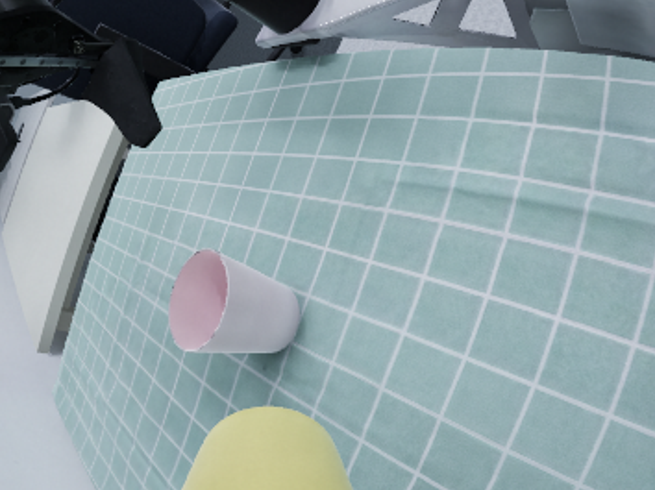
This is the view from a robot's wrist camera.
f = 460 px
**Before the grasp: does the pink cup at x=215, y=307 fit within a 3 cm grip aperture? Yes or no?**
No

**Measure longest side of the pink cup at x=215, y=307. Report lengths in cm.**
10

**Give me the depth of the pink cup at x=215, y=307. Report lengths in cm.**
37

